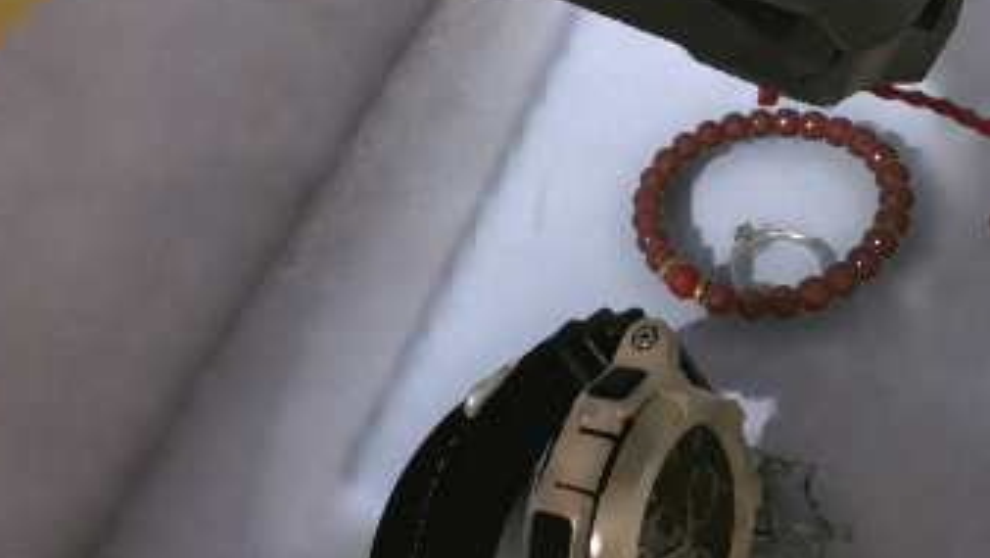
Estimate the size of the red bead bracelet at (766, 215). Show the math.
Real span ≈ 5.9 cm
Edges: (632, 215), (909, 215)
Apparent span = 909 − 632 = 277 px
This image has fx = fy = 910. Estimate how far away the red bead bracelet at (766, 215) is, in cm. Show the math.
Distance = focal length × real span ÷ apparent span = 910 × 5.9 ÷ 277 = 19.4 cm
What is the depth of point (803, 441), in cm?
17.6
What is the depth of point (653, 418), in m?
0.129
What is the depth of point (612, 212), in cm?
22.7
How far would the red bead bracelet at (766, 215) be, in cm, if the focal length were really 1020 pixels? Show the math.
Distance = focal length × real span ÷ apparent span = 1020 × 5.9 ÷ 277 = 21.7 cm
